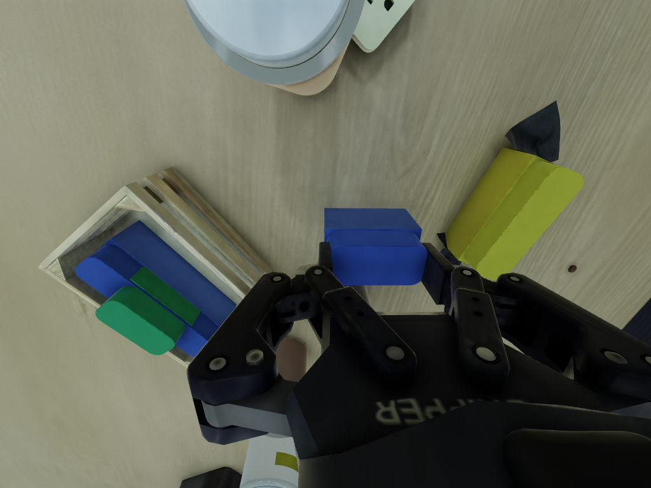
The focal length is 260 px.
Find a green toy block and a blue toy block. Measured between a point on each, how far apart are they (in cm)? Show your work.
Green toy block: at (149, 325), depth ≈ 20.3 cm
Blue toy block: at (374, 255), depth ≈ 15.3 cm
Offset across the image ≈ 17.4 cm
Depth offset = 20.3 - 15.3 = 5.0 cm
Straight-line distance = √(offset across the image² + depth offset²) = √(17.4² + 5.0²) = 18.1 cm
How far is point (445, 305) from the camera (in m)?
0.132
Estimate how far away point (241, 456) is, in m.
0.462
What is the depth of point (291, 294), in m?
0.116
